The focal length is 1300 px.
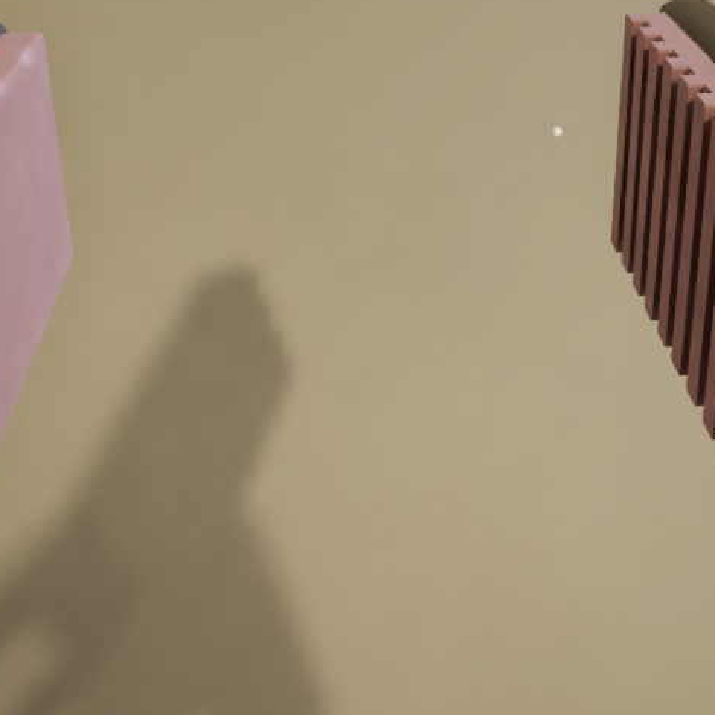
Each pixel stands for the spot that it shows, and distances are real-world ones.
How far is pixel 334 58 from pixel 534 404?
6.1cm

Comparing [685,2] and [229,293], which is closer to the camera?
[685,2]

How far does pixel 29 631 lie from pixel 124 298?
0.05m

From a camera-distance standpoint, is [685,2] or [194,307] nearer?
[685,2]

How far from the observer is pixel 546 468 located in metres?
0.19

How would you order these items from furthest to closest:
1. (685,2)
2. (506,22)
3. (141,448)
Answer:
(506,22), (141,448), (685,2)

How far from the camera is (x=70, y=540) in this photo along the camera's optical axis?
0.18m

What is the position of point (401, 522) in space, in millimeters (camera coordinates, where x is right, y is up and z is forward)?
(6, -23, 186)

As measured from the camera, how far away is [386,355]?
0.19 m

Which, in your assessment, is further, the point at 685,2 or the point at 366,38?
the point at 366,38

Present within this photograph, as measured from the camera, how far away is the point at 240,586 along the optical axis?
7.11 inches

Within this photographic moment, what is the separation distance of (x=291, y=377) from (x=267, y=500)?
1.8 cm

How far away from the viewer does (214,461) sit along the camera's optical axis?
0.18 metres

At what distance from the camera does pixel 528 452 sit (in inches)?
7.49

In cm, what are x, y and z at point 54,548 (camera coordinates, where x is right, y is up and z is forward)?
(-4.1, -2.6, 17.8)

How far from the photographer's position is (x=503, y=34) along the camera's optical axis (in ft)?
0.66

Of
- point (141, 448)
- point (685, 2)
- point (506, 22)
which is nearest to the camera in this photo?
point (685, 2)

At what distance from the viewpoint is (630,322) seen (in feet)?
0.64

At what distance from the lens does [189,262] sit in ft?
0.62

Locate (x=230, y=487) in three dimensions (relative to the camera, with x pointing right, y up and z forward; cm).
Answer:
(-1.8, -1.8, 18.3)
